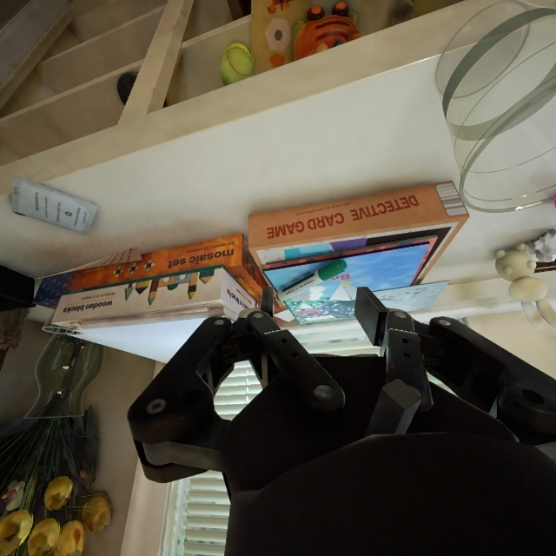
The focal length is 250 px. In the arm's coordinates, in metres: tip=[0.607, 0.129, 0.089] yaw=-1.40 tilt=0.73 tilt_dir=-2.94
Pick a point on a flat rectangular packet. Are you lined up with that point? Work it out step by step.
Flat rectangular packet: pixel (40, 201)
Where the gripper would land if lowered straight down: (298, 156)
Gap right in the image ≈ -0.282 m
Gap up in the image ≈ -0.047 m
Image right, in the arm's axes = (cos(yaw), sin(yaw)) = (cos(-1.40), sin(-1.40)) = (0.170, -0.985)
Image up, in the arm's axes = (-sin(yaw), cos(yaw)) = (0.985, 0.170)
Move = gap right · image right + gap up · image up = -0.282 · (0.170, -0.985) + (-0.047) · (0.985, 0.170) = (-0.094, 0.270) m
New position = tip + move = (0.607, 0.129) + (-0.094, 0.270) = (0.513, 0.399) m
Length of the move = √((-0.094)² + 0.270²) = 0.286 m
Lined up (within 0.02 m)? 0.286 ≥ 0.02, so no
